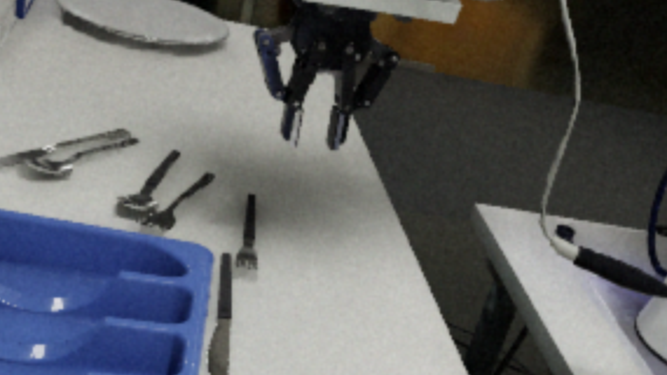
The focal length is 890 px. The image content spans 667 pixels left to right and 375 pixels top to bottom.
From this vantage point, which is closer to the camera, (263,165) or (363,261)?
(363,261)

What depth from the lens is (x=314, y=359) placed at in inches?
29.55

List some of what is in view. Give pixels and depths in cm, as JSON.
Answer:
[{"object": "white plate", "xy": [179, 17], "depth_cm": 160.1}]

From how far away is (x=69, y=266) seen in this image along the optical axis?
30.79 inches

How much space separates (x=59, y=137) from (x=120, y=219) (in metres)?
0.20

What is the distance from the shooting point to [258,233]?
3.089ft

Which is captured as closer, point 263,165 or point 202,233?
point 202,233

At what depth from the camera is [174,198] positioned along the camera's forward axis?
0.97 meters

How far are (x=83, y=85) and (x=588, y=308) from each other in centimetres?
71.6

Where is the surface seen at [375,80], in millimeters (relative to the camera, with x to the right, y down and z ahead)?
(40, -98, 830)

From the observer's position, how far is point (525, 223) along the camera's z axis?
3.505 ft

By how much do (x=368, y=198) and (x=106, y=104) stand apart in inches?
14.11

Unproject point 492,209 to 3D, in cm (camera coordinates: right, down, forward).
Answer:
(19.7, 2.8, 108.5)

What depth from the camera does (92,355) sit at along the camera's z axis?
2.167 feet

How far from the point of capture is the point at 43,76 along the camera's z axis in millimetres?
1212

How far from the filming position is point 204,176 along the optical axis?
1.03 metres

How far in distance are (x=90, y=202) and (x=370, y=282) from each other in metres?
0.29
